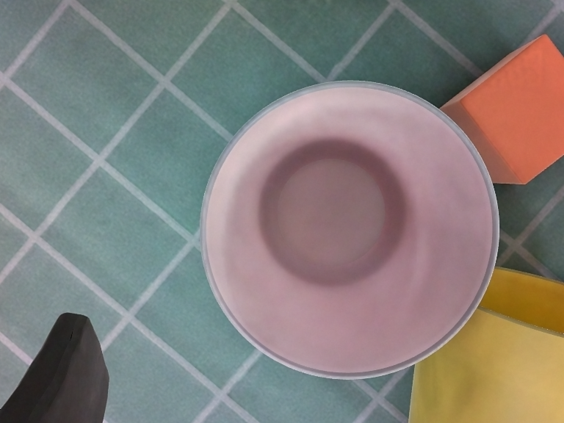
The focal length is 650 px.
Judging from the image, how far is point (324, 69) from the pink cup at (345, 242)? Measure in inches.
2.6 in.
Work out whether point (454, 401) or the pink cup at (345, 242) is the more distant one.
The pink cup at (345, 242).
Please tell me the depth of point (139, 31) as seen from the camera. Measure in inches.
9.7 in.
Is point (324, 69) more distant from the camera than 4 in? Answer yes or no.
Yes.
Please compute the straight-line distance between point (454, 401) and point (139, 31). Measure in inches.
6.7 in.
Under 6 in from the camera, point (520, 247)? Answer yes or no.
No.
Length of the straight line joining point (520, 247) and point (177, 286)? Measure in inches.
5.2 in.
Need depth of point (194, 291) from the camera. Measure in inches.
9.9 in.
